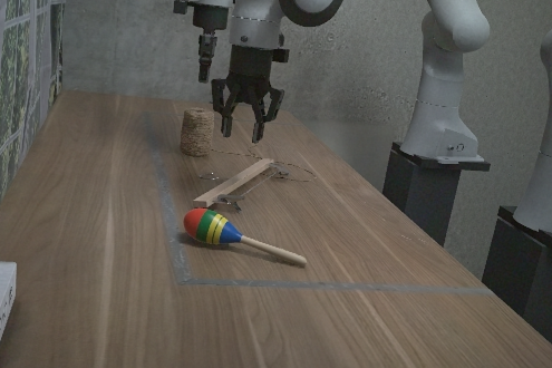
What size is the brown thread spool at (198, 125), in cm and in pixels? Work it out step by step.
Physical size ≈ 11.2 cm
Edges: (193, 157), (201, 108)
Size in the image = sqrt((201 - 193)^2 + (157 - 108)^2) = 50 px
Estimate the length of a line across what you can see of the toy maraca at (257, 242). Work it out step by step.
Physical size ≈ 19.1 cm
Edges: (184, 218), (305, 259)
Size in the image = sqrt((305 - 184)^2 + (259 - 218)^2) = 128 px
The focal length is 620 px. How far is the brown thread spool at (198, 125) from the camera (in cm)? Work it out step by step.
Depth = focal length * physical size / size in the image = 620 * 11.2 / 50 = 138.9 cm
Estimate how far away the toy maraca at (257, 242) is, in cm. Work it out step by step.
Depth = focal length * physical size / size in the image = 620 * 19.1 / 128 = 92.5 cm
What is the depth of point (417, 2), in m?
2.083
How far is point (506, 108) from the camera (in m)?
2.273
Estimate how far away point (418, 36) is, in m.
2.120
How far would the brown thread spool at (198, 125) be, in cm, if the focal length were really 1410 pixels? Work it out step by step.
Depth = focal length * physical size / size in the image = 1410 * 11.2 / 50 = 315.8 cm
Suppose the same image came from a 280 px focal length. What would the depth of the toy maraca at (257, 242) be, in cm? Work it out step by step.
Depth = focal length * physical size / size in the image = 280 * 19.1 / 128 = 41.8 cm
